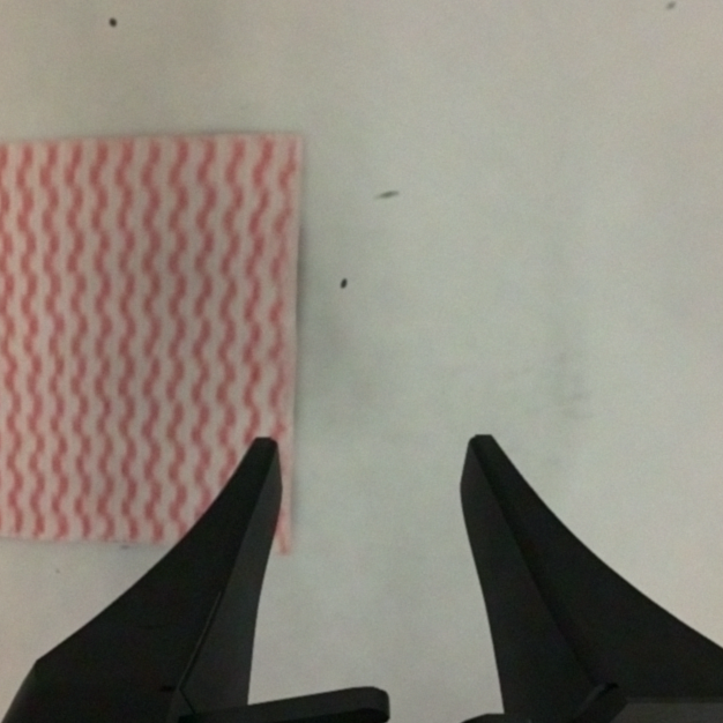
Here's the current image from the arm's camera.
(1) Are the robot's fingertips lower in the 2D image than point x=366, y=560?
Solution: No.
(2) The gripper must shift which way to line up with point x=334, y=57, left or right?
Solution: Left.
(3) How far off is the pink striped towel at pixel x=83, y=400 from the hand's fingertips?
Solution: 221 millimetres.
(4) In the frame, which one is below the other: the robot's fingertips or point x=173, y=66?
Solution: The robot's fingertips.
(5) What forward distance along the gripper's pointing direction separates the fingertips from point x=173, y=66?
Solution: 221 millimetres.
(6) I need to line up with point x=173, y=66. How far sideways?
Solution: 105 millimetres left.
